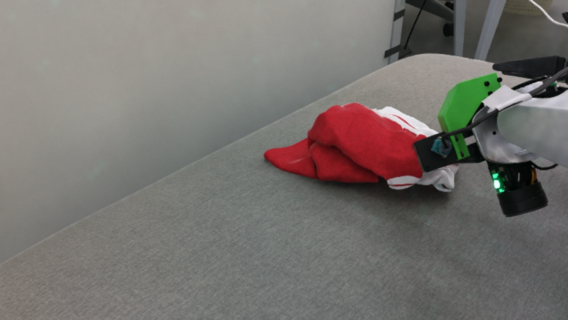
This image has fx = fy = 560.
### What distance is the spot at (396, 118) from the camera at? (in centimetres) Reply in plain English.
Estimated at 68.5 centimetres.

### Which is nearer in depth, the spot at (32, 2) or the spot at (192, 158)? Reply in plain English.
The spot at (32, 2) is closer to the camera.

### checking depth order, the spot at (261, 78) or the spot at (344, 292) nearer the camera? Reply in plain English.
It's the spot at (344, 292).

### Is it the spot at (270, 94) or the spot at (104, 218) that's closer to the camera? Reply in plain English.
The nearer one is the spot at (104, 218).

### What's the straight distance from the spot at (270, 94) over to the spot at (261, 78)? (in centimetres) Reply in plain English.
approx 4.9 centimetres

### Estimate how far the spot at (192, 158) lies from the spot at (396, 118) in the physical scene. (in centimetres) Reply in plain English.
Roughly 48.9 centimetres.

